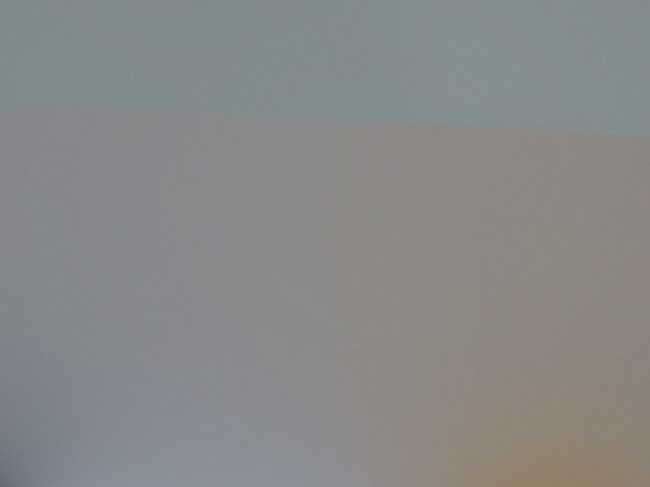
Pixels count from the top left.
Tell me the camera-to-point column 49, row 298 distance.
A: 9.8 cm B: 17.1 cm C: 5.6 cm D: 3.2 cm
A: 9.8 cm
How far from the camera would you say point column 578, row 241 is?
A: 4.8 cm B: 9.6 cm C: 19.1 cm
B: 9.6 cm
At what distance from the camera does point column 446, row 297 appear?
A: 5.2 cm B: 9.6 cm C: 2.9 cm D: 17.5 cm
B: 9.6 cm
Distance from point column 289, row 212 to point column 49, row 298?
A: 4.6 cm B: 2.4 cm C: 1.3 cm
B: 2.4 cm
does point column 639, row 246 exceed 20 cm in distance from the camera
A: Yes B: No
B: No
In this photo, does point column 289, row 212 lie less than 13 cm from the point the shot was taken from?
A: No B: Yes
B: Yes
